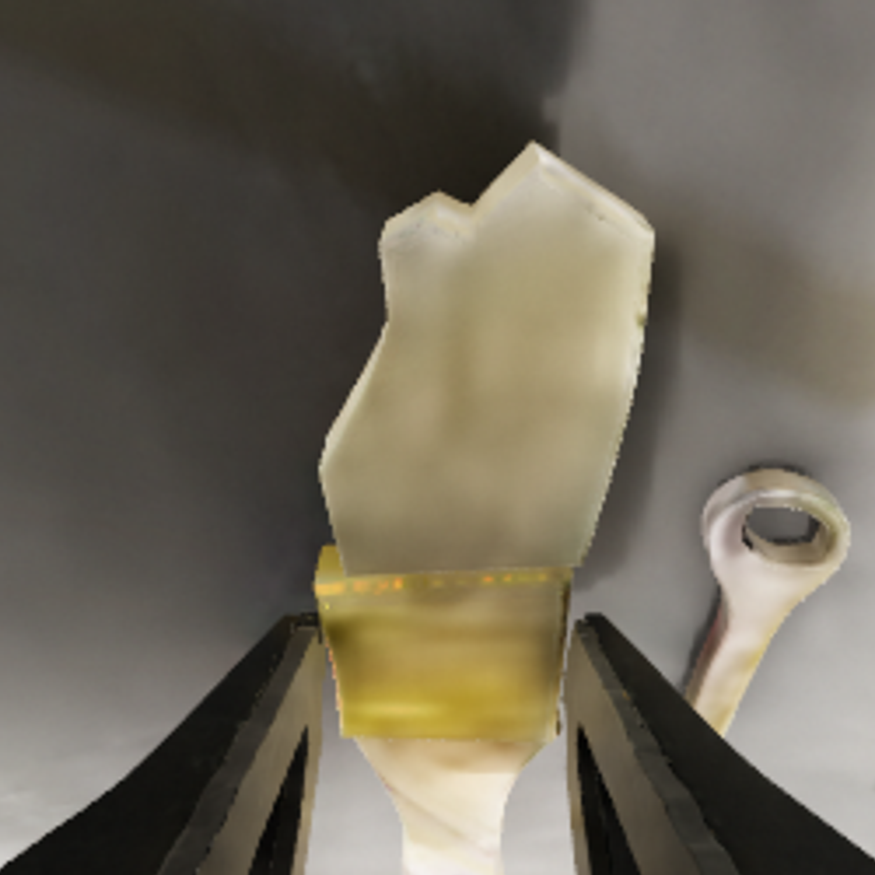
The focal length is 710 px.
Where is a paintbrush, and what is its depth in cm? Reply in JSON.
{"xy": [453, 530], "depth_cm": 8.3}
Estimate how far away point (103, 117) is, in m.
0.098
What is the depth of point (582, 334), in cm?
7.0
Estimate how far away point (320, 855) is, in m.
0.193
